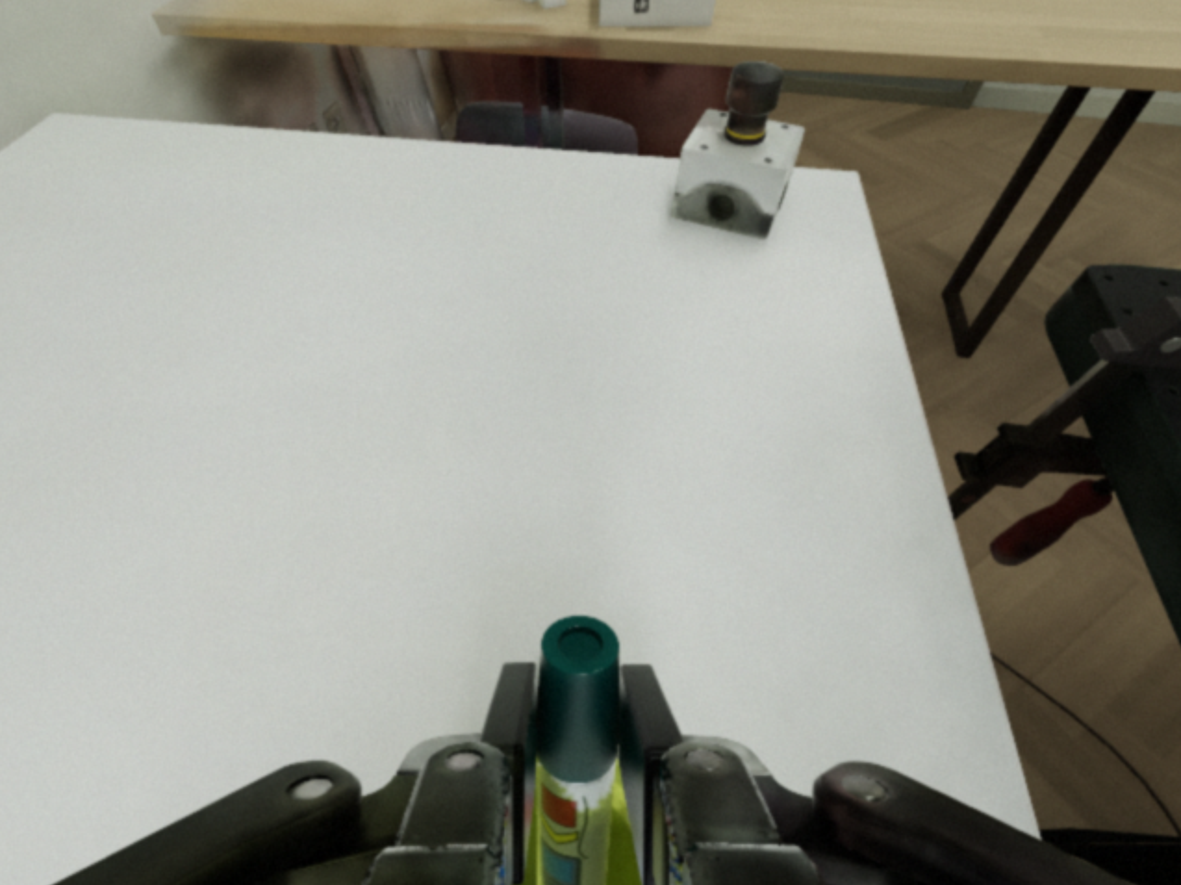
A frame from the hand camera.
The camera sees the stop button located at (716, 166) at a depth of 0.426 m.
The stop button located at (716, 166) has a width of 0.082 m.
